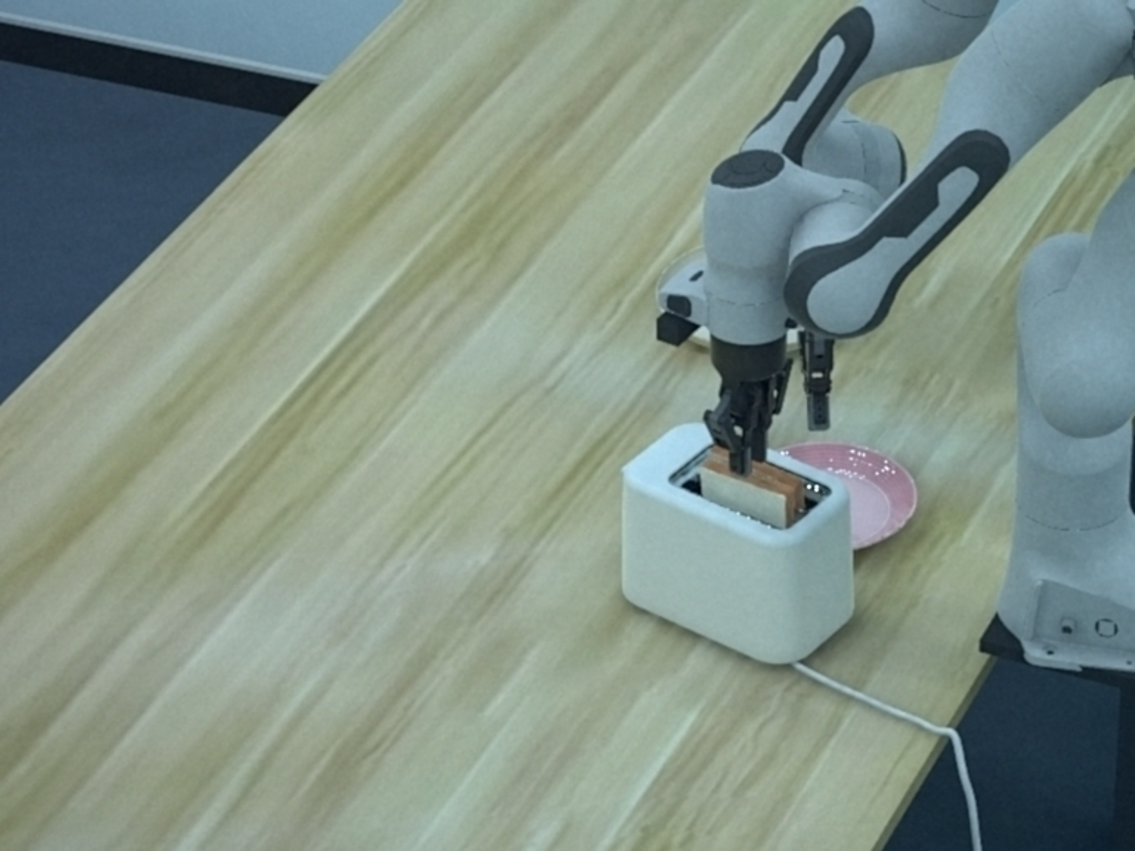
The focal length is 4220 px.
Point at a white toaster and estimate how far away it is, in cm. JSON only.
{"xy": [784, 588], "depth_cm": 418.1}
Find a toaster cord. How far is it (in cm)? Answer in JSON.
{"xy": [942, 732], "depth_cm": 414.0}
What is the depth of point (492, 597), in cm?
435.0
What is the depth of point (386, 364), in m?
4.71
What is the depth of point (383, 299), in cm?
481.3
